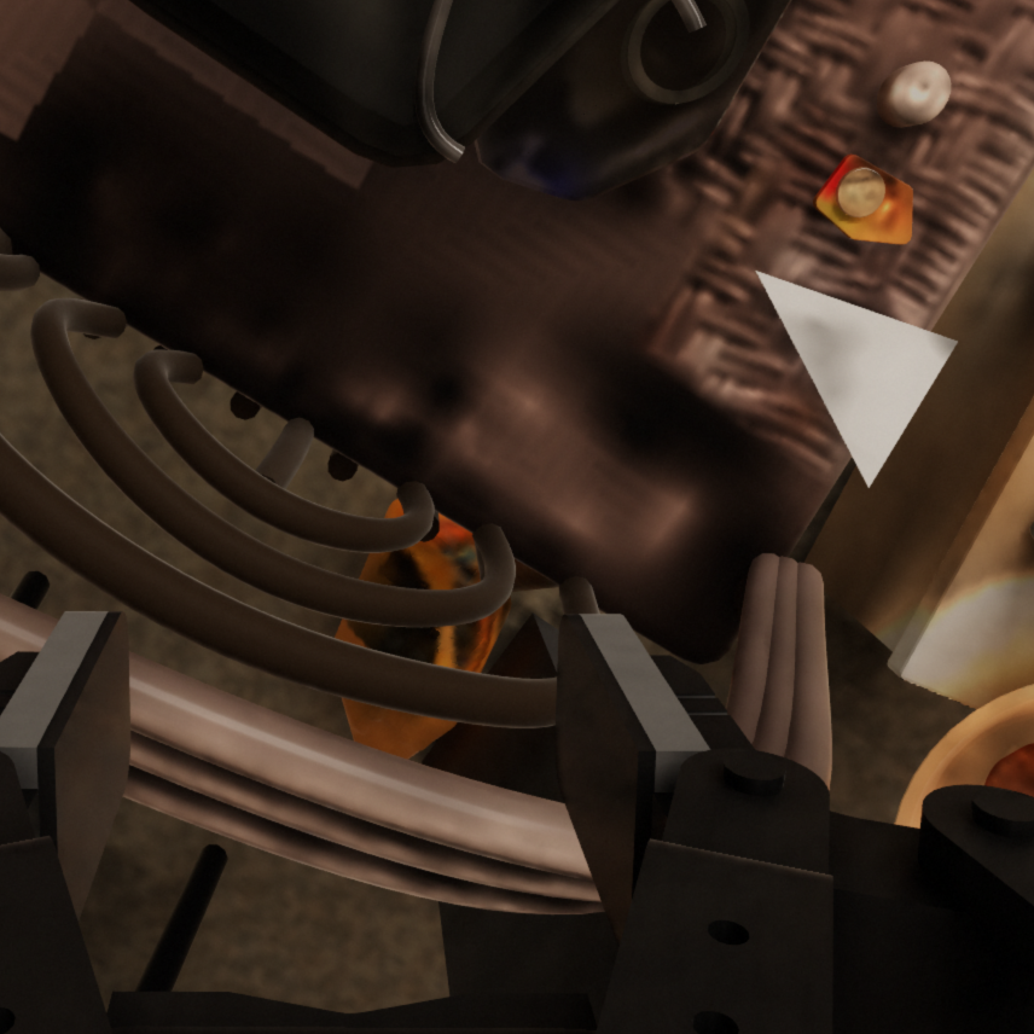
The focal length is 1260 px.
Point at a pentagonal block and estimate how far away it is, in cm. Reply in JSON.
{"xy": [863, 195], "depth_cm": 50.8}
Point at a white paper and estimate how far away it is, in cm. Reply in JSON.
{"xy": [877, 384], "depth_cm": 52.2}
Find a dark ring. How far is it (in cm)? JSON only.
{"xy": [730, 1], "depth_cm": 46.7}
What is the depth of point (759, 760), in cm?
10.6
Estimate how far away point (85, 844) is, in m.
0.127
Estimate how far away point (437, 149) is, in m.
0.433
